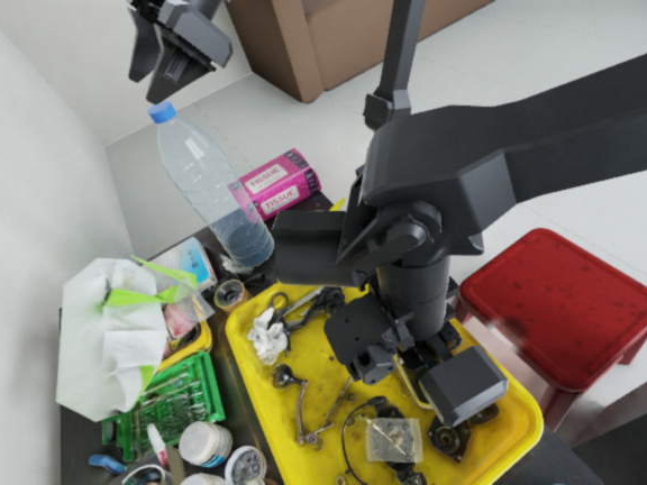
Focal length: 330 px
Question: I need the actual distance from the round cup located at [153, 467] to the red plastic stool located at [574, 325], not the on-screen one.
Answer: 708 mm

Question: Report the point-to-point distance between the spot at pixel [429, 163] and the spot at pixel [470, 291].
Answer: 597 mm

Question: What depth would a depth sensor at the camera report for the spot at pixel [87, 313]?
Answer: 548 mm

